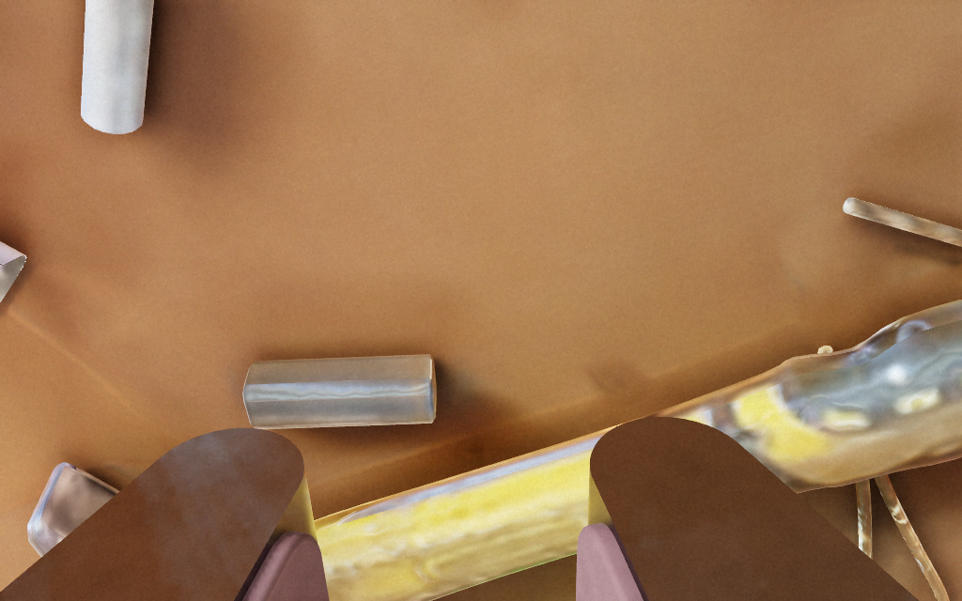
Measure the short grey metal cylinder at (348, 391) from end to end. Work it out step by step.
Physical size ≈ 4.2 cm
Endpoints: (243, 395), (436, 388)
Size in the image = √((436 − 243)² + (395 − 388)²) = 193 px
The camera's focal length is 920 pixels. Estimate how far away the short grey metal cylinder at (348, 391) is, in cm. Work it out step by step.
Depth = focal length × physical size ÷ size in the image = 920 × 4.2 ÷ 193 = 20.0 cm
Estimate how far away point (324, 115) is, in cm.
17.0
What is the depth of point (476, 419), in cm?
22.0
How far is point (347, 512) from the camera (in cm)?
22.7
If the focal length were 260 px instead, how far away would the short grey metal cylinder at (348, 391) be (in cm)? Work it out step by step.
Depth = focal length × physical size ÷ size in the image = 260 × 4.2 ÷ 193 = 5.7 cm
